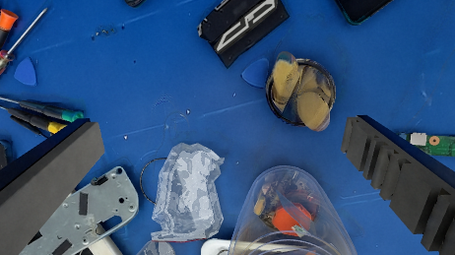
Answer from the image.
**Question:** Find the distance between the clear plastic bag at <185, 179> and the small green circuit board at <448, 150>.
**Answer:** 0.246 m

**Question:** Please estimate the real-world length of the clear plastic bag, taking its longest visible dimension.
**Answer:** 0.110 m

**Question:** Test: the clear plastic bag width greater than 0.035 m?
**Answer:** yes

